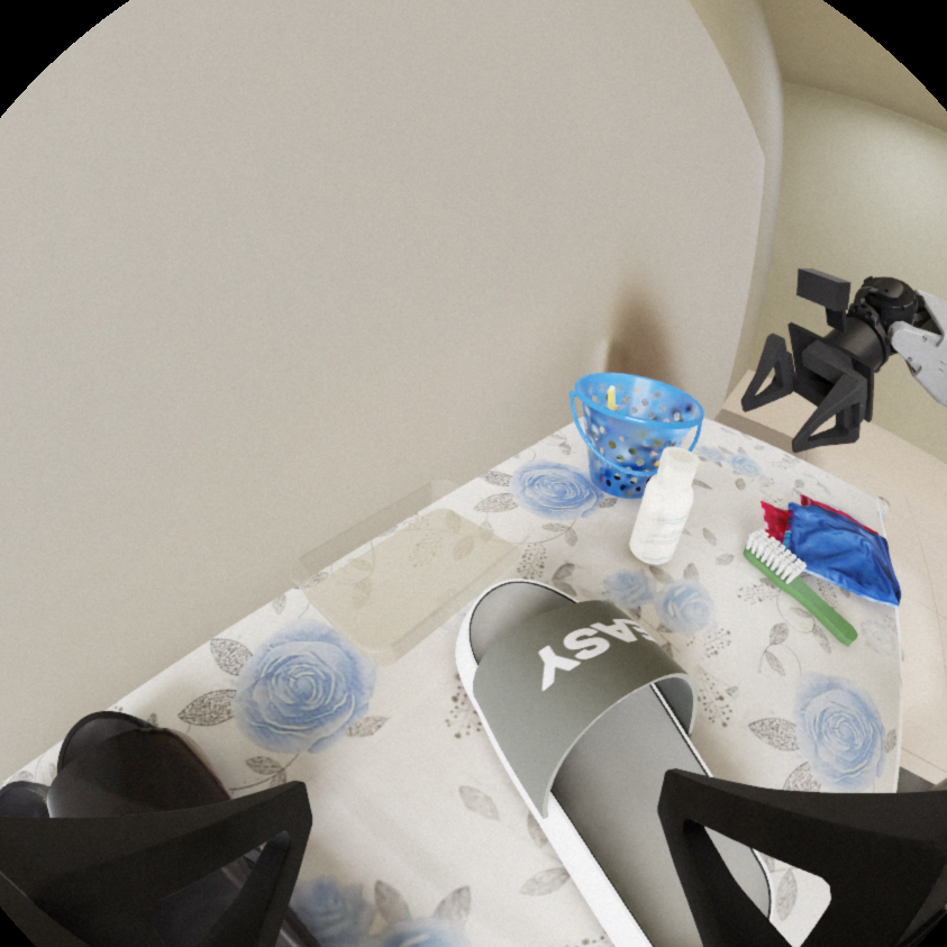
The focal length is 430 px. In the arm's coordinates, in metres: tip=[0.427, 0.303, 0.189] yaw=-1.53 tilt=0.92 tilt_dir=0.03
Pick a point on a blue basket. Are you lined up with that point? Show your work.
Blue basket: at (594, 384)
Going straight down, the gripper lands at: (475, 864)
Gap right in the picture ~ 0.130 m
Gap up in the picture ~ 0.425 m
Picture right, in the arm's axes = (cos(yaw), sin(yaw)) = (cos(-1.53), sin(-1.53)) = (0.041, -0.999)
Picture up, in the arm's axes = (-sin(yaw), cos(yaw)) = (0.999, 0.041)
Move = gap right * picture right + gap up * picture up = 0.130 * (0.041, -0.999) + 0.425 * (0.999, 0.041) = (0.430, -0.112) m
Goal = tip + move = (0.427, 0.303) + (0.430, -0.112) = (0.857, 0.191) m
Length of the move = sqrt(0.430**2 + (-0.112)**2) = 0.444 m
Lined up (within 0.02 m)? 0.444 >= 0.02, so no
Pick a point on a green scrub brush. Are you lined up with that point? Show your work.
Green scrub brush: at (773, 570)
Going straight down, the gripper lands at: (475, 864)
Gap right in the picture ~ 0.282 m
Gap up in the picture ~ 0.210 m
Picture right, in the arm's axes = (cos(yaw), sin(yaw)) = (cos(-1.53), sin(-1.53)) = (0.041, -0.999)
Picture up, in the arm's axes = (-sin(yaw), cos(yaw)) = (0.999, 0.041)
Move = gap right * picture right + gap up * picture up = 0.282 * (0.041, -0.999) + 0.210 * (0.999, 0.041) = (0.221, -0.273) m
Goal = tip + move = (0.427, 0.303) + (0.221, -0.273) = (0.648, 0.030) m
Length of the move = sqrt(0.221**2 + (-0.273)**2) = 0.351 m
Lined up (within 0.02 m)? 0.351 >= 0.02, so no
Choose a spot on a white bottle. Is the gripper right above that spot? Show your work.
White bottle: at (665, 524)
Going straight down, the gripper lands at: (475, 864)
Gap right in the picture ~ 0.155 m
Gap up in the picture ~ 0.232 m
Picture right, in the arm's axes = (cos(yaw), sin(yaw)) = (cos(-1.53), sin(-1.53)) = (0.041, -0.999)
Picture up, in the arm's axes = (-sin(yaw), cos(yaw)) = (0.999, 0.041)
Move = gap right * picture right + gap up * picture up = 0.155 * (0.041, -0.999) + 0.232 * (0.999, 0.041) = (0.238, -0.145) m
Goal = tip + move = (0.427, 0.303) + (0.238, -0.145) = (0.665, 0.158) m
Length of the move = sqrt(0.238**2 + (-0.145)**2) = 0.279 m
Lined up (within 0.02 m)? 0.279 >= 0.02, so no
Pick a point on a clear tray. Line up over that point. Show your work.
Clear tray: at (395, 549)
Going straight down, the gripper lands at: (475, 864)
Gap right in the picture ~ -0.071 m
Gap up in the picture ~ 0.247 m
Picture right, in the arm's axes = (cos(yaw), sin(yaw)) = (cos(-1.53), sin(-1.53)) = (0.041, -0.999)
Picture up, in the arm's axes = (-sin(yaw), cos(yaw)) = (0.999, 0.041)
Move = gap right * picture right + gap up * picture up = -0.071 * (0.041, -0.999) + 0.247 * (0.999, 0.041) = (0.244, 0.081) m
Goal = tip + move = (0.427, 0.303) + (0.244, 0.081) = (0.671, 0.384) m
Length of the move = sqrt(0.244**2 + 0.081**2) = 0.257 m
Lined up to begin with (within 0.02 m)? 0.257 >= 0.02, so no
